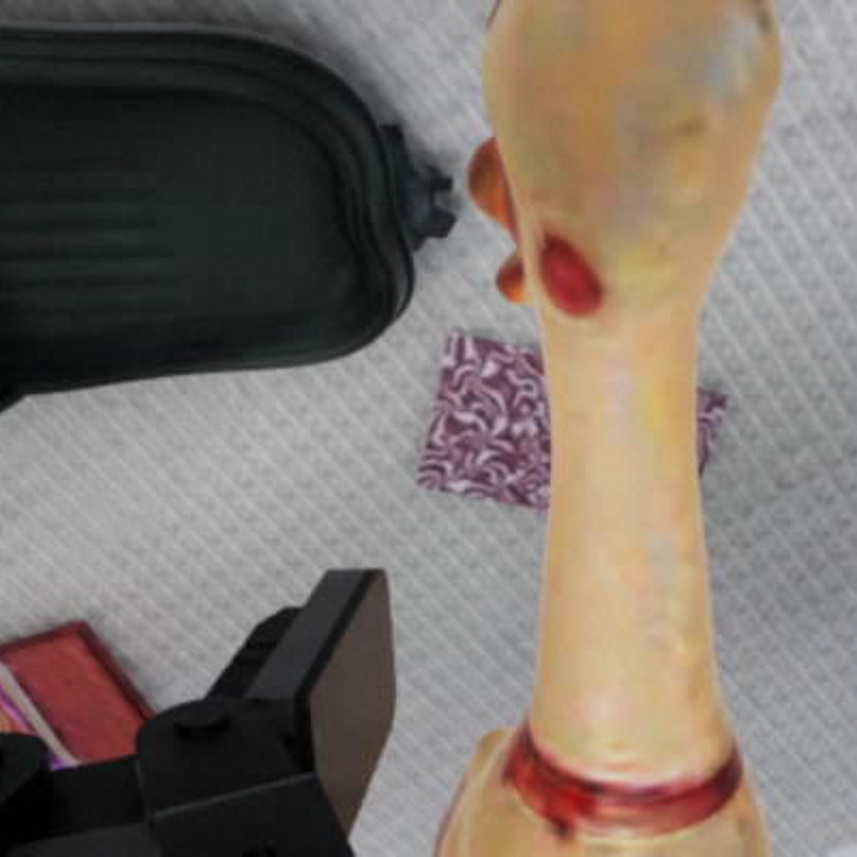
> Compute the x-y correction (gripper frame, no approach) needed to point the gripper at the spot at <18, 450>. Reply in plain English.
The sideways and vertical offset from the gripper's axis to the spot at <18, 450> is 195mm left and 41mm down.
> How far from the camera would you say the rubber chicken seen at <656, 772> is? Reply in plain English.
Approximately 217mm.
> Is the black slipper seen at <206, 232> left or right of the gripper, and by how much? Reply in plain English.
113mm left, more or less.
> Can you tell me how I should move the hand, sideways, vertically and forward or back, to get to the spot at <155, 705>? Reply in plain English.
Move the gripper 175mm left, 151mm down and 257mm forward.
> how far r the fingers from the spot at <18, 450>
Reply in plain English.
roughly 298mm
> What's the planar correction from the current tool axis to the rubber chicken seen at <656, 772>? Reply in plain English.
5mm right and 51mm down, then it's aligned.
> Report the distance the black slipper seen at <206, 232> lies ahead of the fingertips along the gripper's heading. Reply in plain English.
Around 180mm forward.
